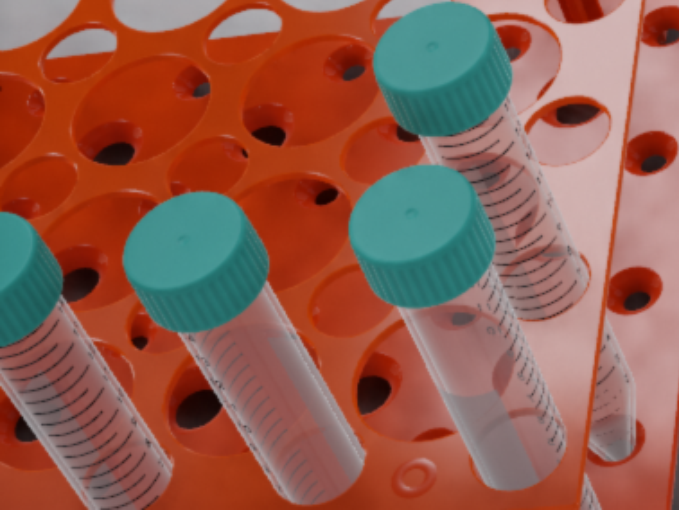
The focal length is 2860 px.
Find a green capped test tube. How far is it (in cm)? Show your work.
Pixel: (309, 473)
Edge pixels: (237, 427), (321, 377)
Apparent size = sqrt((321 - 237)^2 + (427 - 377)^2) = 98 px
Physical size ≈ 1.6 cm
Depth = focal length * physical size / apparent size = 2860 * 1.6 / 98 = 46.7 cm
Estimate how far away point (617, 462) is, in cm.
54.1
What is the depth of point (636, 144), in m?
0.59
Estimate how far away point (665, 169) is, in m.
0.59
